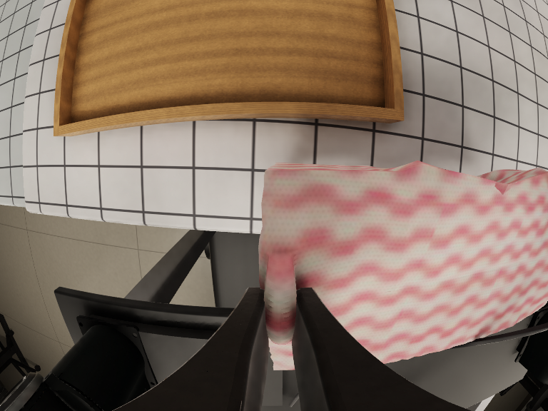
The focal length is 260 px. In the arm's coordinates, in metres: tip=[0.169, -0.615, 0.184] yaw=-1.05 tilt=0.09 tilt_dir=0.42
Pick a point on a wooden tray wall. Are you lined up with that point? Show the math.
Wooden tray wall: pixel (387, 13)
Going straight down, the gripper lands at: (274, 218)
Error right in the image: about 0.087 m
Error up in the image: about 0.167 m
Image right, in the arm's axes = (cos(yaw), sin(yaw)) = (cos(-1.05), sin(-1.05)) = (0.498, -0.867)
Image up, in the arm's axes = (-sin(yaw), cos(yaw)) = (0.867, 0.498)
Move = error right * image right + error up * image up = 0.087 * (0.498, -0.867) + 0.167 * (0.867, 0.498) = (0.188, 0.008) m
New position = tip + move = (0.169, -0.615) + (0.188, 0.008) = (0.357, -0.607) m
Distance to move = sqrt(0.188^2 + 0.008^2) = 0.188 m
Lined up (within 0.02 m)? 0.188 >= 0.02, so no
